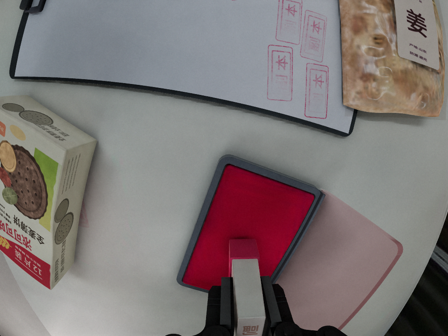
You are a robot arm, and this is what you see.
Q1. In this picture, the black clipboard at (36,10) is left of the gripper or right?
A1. Should be left.

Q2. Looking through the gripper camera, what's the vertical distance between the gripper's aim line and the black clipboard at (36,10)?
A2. Just 209 millimeters up.

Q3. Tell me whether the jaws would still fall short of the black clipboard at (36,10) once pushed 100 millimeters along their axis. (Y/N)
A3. N

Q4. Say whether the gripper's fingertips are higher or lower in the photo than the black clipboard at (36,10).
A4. In the photo, the gripper's fingertips appear lower than the black clipboard at (36,10).

